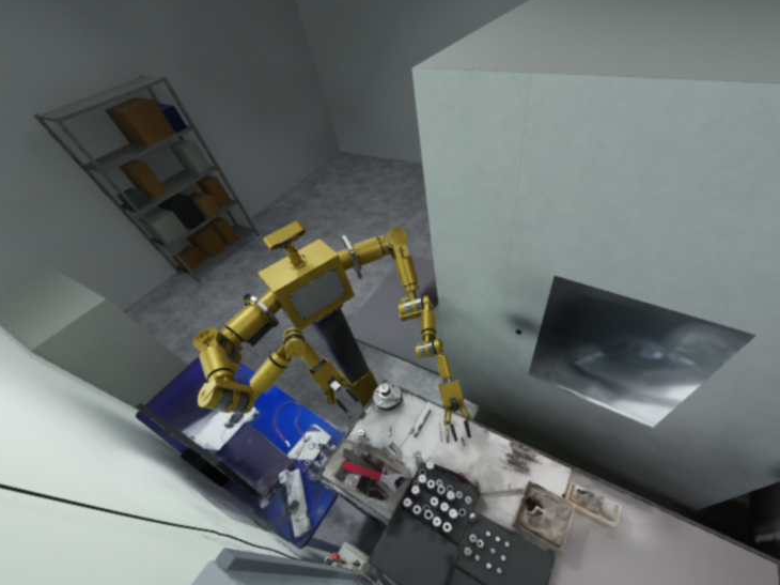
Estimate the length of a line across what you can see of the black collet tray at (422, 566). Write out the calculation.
Real span ~ 25.6 cm
Opposite edges: (389, 520), (458, 548)
Span in pixels = sqrt((458 - 389)**2 + (548 - 520)**2) = 74 px
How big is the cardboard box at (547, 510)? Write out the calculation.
Real span ~ 16.6 cm
Opposite edges: (534, 538), (556, 494)
Span in pixels = sqrt((556 - 534)**2 + (538 - 494)**2) = 49 px
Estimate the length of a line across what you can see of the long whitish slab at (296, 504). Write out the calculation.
Real span ~ 30.2 cm
Opposite edges: (289, 470), (302, 534)
Span in pixels = sqrt((302 - 289)**2 + (534 - 470)**2) = 65 px
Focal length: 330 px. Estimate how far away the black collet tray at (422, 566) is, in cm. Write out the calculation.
Depth = focal length * real span / span in pixels = 330 * 25.6 / 74 = 114.2 cm
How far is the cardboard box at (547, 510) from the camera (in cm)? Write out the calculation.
Depth = focal length * real span / span in pixels = 330 * 16.6 / 49 = 111.8 cm
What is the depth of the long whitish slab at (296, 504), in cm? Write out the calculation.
Depth = focal length * real span / span in pixels = 330 * 30.2 / 65 = 153.3 cm
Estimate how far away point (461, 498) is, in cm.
119.8
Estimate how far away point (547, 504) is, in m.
1.135
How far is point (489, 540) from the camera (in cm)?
111.4
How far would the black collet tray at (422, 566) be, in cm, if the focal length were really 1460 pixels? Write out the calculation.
Depth = focal length * real span / span in pixels = 1460 * 25.6 / 74 = 505.1 cm
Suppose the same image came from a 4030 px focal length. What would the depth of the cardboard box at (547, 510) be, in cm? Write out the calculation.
Depth = focal length * real span / span in pixels = 4030 * 16.6 / 49 = 1365.3 cm
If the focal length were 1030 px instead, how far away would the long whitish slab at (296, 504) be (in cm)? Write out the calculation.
Depth = focal length * real span / span in pixels = 1030 * 30.2 / 65 = 478.6 cm
